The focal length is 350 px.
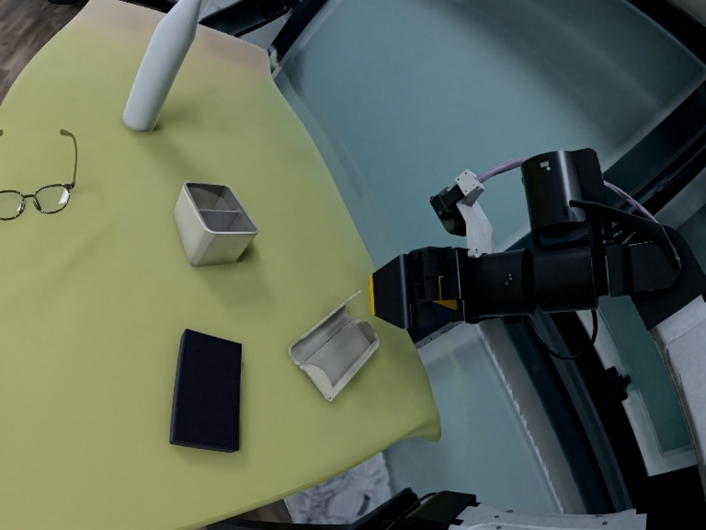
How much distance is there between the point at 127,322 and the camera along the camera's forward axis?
1.184 ft

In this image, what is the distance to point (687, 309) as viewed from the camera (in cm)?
15.6

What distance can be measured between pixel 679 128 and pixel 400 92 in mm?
935

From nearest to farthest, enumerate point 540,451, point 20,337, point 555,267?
1. point 555,267
2. point 20,337
3. point 540,451

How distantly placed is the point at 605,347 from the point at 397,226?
2.673 ft

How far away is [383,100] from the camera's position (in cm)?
121.9

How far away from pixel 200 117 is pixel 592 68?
1.020 metres

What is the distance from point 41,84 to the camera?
415 mm

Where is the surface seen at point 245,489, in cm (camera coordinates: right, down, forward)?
(-12.6, 26.3, 33.8)

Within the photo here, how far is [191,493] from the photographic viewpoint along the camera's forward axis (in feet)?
0.969

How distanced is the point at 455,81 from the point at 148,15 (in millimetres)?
1051

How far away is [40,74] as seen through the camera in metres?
0.420

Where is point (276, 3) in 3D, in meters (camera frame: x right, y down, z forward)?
(-0.416, -1.416, 1.483)

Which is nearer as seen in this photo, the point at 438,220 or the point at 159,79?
the point at 159,79

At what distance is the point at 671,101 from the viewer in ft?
1.784

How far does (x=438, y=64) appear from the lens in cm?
104.9
